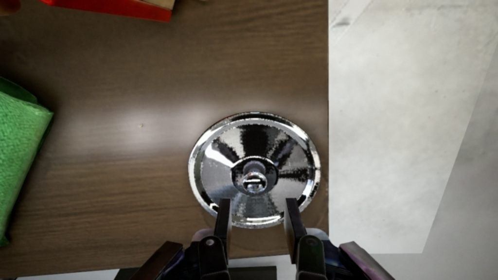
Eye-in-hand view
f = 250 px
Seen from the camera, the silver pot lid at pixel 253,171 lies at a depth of 180 millimeters.
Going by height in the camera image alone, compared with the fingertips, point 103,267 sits lower.
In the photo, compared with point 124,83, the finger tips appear lower.
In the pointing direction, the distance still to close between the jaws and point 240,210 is 21 millimeters.
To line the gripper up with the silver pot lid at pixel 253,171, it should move 3 millimeters left and 21 millimeters up.
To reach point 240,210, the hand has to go left.
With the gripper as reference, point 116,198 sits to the left.
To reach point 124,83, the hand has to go left.
